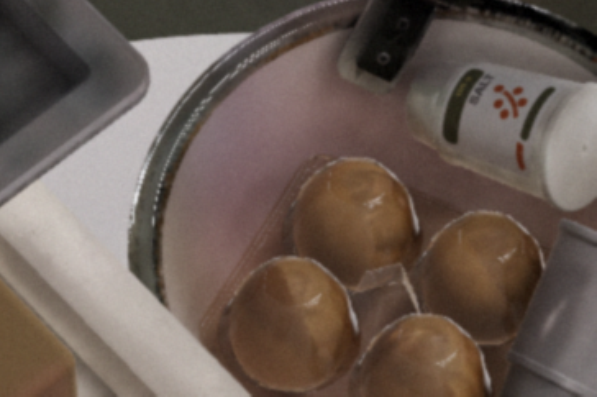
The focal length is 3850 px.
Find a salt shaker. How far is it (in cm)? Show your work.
Pixel: (492, 110)
Edges: (494, 180), (517, 69)
Apparent size = √((517 − 494)² + (180 − 69)²) = 113 px
Real size ≈ 3.9 cm
Depth = focal length × real size / apparent size = 3850 × 3.9 / 113 = 132.9 cm
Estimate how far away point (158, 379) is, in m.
1.03
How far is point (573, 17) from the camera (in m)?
2.92
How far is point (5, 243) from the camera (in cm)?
105.0
